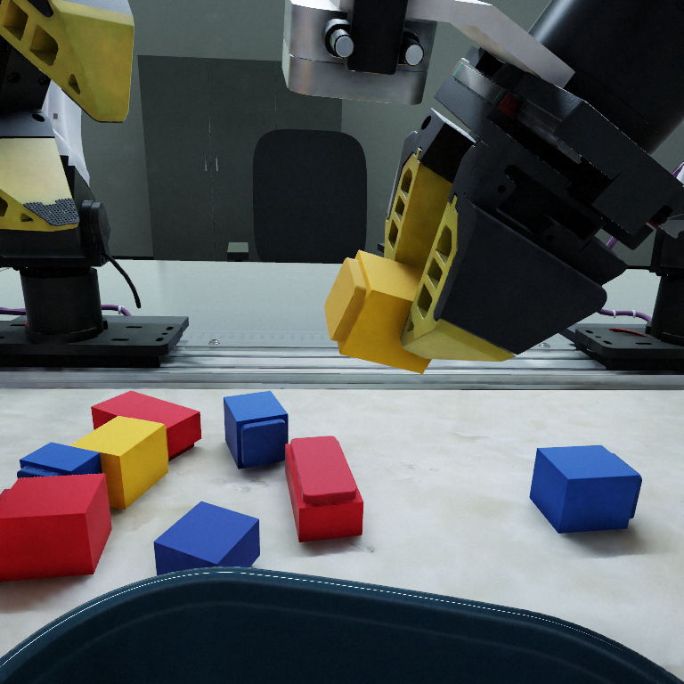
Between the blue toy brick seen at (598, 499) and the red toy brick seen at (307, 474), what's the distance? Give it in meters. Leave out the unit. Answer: 0.147
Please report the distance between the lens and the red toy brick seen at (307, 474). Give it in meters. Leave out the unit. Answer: 0.269
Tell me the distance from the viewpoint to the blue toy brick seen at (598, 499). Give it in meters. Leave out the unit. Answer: 0.264
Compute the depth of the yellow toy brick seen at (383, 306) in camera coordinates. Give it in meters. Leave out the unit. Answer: 0.198
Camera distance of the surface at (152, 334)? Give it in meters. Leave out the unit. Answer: 0.502
